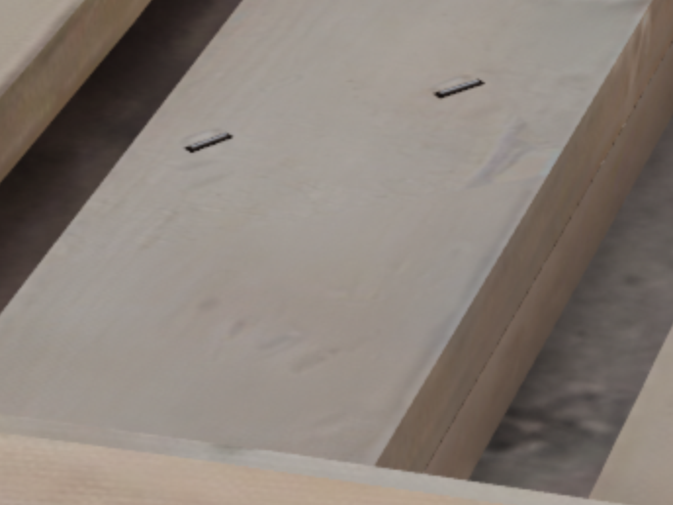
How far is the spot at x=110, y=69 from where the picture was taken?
1016 mm
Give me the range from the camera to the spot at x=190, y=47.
1025 mm
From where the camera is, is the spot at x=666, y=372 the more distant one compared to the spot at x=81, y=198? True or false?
false
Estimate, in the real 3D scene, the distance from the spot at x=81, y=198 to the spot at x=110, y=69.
59 mm
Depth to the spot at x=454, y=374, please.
847 mm
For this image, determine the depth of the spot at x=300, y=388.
825 mm
